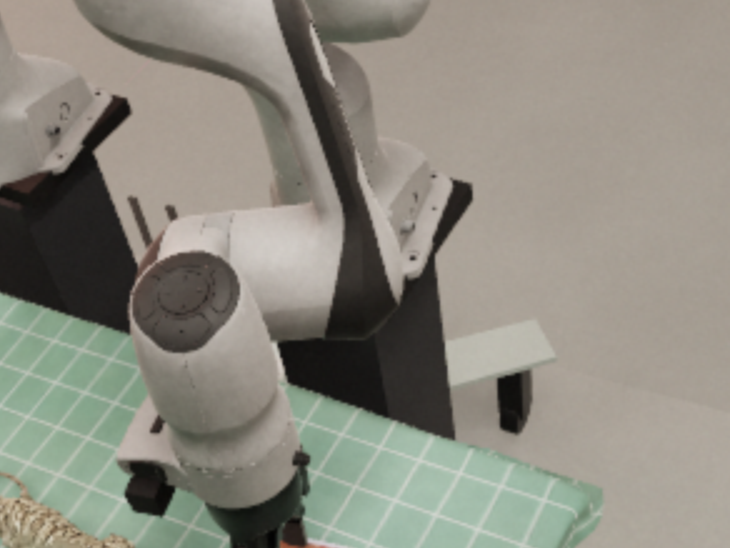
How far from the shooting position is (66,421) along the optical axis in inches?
43.30

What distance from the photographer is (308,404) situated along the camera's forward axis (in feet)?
3.52

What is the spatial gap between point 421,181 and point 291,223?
46.3 centimetres

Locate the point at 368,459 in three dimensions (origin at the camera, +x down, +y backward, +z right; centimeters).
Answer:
(17.3, -101.9, 0.3)

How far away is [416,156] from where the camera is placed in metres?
1.19

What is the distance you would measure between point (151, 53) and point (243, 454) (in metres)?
0.27

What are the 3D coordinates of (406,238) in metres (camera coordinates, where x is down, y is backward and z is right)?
(-0.037, -1.179, 0.043)

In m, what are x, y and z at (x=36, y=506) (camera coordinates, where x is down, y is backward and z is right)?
(0.209, -0.972, -0.295)

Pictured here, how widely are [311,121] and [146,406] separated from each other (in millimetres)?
261

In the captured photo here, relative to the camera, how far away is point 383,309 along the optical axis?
2.487ft

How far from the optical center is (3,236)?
56.10 inches

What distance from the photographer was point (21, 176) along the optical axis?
1.36m

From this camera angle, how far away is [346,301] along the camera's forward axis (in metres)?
0.74

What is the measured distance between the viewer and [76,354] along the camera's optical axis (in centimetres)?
116.5

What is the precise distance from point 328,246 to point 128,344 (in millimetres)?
494

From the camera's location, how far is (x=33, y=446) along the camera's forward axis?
3.548ft
